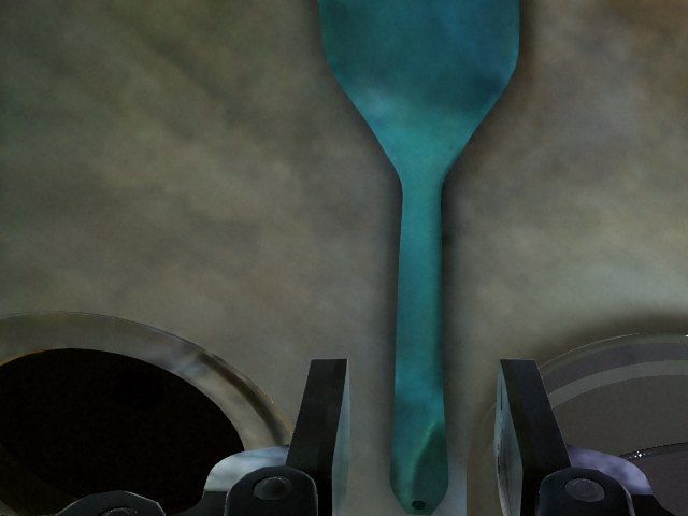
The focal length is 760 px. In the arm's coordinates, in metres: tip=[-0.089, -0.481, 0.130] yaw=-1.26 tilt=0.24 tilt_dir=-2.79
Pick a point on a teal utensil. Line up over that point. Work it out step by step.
Teal utensil: at (446, 45)
Spot straight below the gripper: (419, 292)
Offset right in the picture ~ 0.006 m
Offset up in the picture ~ 0.057 m
Picture right, in the arm's axes = (cos(yaw), sin(yaw)) = (cos(-1.26), sin(-1.26)) = (0.306, -0.952)
Picture up, in the arm's axes = (-sin(yaw), cos(yaw)) = (0.952, 0.306)
Move = offset right * picture right + offset up * picture up = 0.006 * (0.306, -0.952) + 0.057 * (0.952, 0.306) = (0.056, 0.012) m
New position = tip + move = (-0.089, -0.481) + (0.056, 0.012) = (-0.033, -0.469) m
Distance to move = sqrt(0.056**2 + 0.012**2) = 0.057 m
Lined up before the move (within 0.02 m)? 0.057 >= 0.02, so no
